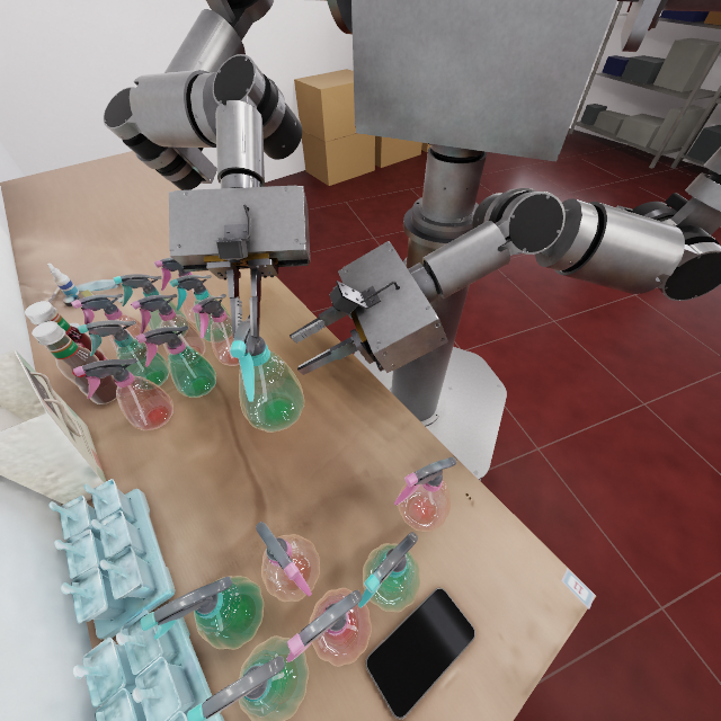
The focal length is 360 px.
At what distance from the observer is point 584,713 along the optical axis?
998 millimetres

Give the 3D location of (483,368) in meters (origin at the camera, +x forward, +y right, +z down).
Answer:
(1.320, 0.457, 0.031)

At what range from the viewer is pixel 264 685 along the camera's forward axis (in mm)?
378

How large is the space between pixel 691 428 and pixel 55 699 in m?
2.145

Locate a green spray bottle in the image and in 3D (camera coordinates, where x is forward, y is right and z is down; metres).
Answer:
[221, 629], at (0.449, -0.175, 0.339)

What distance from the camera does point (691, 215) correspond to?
453 millimetres

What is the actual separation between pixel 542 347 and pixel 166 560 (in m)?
1.867

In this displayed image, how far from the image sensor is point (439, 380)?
1.022m

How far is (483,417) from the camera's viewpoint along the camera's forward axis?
1.187 m

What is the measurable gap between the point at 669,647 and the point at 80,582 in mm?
1565

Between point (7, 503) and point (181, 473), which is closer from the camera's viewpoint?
point (7, 503)

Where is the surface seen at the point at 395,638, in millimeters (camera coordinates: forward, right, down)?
(513, 51, 400)

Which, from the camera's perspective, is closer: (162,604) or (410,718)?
(410,718)

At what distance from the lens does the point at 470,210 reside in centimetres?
66.3

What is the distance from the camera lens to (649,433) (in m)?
1.552

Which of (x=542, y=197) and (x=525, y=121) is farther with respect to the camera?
(x=525, y=121)

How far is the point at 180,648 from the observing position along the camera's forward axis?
500 millimetres

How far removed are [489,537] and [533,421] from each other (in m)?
1.138

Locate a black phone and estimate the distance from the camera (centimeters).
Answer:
[395, 670], 49.0 centimeters
